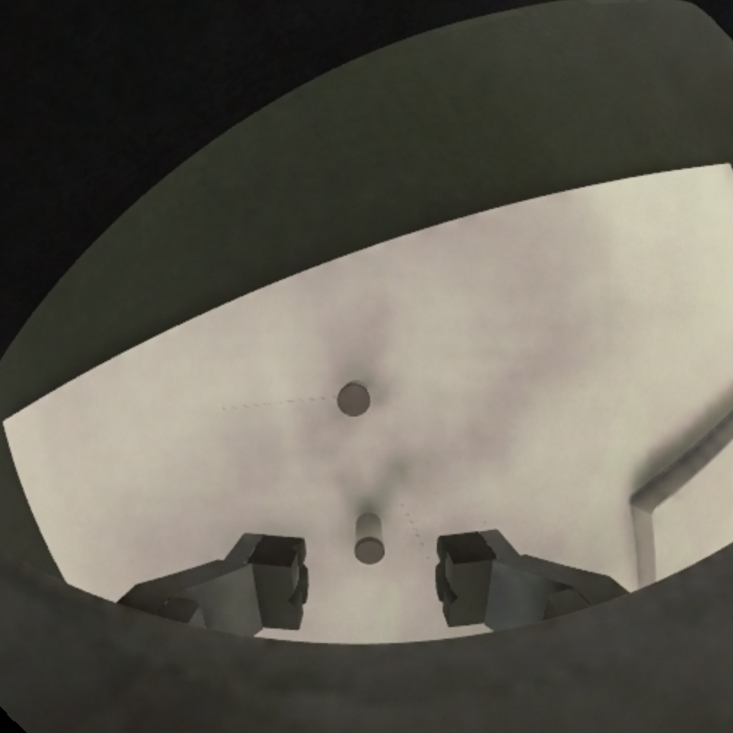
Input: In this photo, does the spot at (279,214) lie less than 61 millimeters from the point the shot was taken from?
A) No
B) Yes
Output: A
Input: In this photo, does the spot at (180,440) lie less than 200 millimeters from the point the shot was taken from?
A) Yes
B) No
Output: A
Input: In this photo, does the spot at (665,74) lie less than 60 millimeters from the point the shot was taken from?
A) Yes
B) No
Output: B
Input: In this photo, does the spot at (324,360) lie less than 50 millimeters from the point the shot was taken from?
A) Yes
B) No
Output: B
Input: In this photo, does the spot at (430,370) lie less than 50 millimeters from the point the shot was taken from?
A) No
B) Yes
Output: A
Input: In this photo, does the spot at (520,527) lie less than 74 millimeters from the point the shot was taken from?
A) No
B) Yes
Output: A
